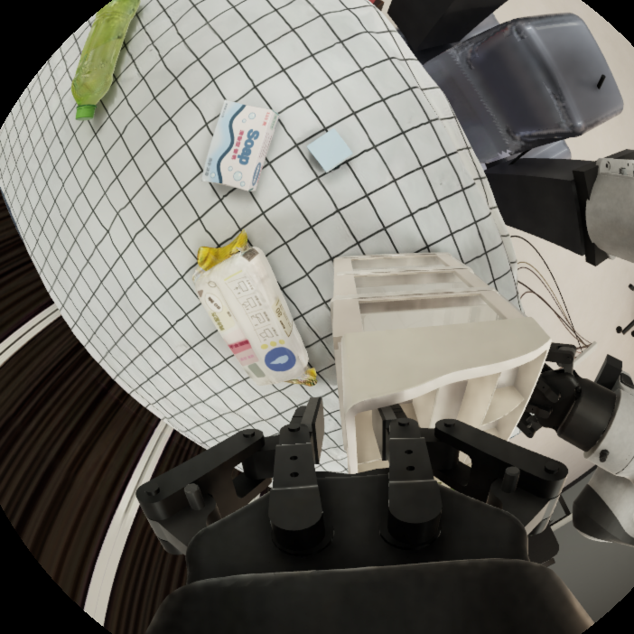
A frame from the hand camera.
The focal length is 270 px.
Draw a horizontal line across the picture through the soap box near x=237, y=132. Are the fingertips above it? no
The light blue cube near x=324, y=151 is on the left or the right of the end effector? left
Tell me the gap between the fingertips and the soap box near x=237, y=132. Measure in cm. ~29.0 centimetres
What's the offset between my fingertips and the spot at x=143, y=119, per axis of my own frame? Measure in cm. 27.1 centimetres to the left, 31.3 centimetres up, 10.5 centimetres forward
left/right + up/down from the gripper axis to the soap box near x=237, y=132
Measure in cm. 11.4 centimetres to the left, 24.5 centimetres up
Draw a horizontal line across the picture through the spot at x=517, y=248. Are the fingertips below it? yes
